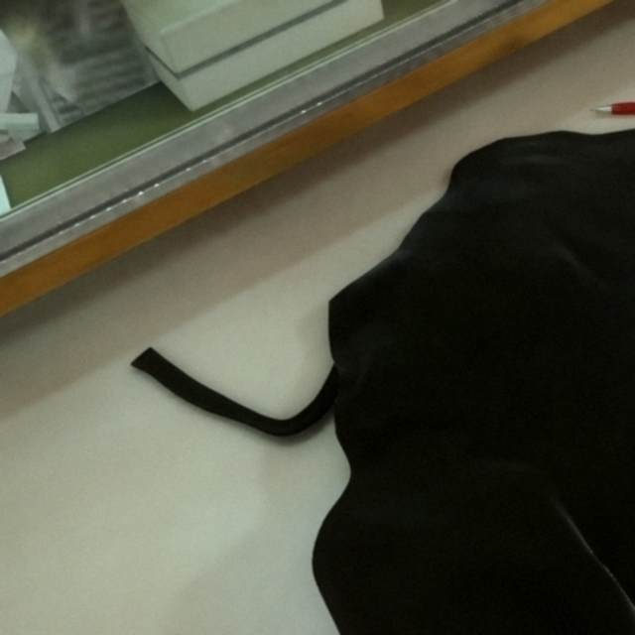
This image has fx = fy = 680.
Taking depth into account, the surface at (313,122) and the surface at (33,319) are 29.1 centimeters apart.
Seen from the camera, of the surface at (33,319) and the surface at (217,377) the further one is the surface at (33,319).
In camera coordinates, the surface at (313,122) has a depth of 49.1 centimeters.
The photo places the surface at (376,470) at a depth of 35.0 centimeters.
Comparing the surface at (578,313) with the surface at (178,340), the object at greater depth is the surface at (178,340).
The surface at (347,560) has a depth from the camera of 29.6 centimeters.
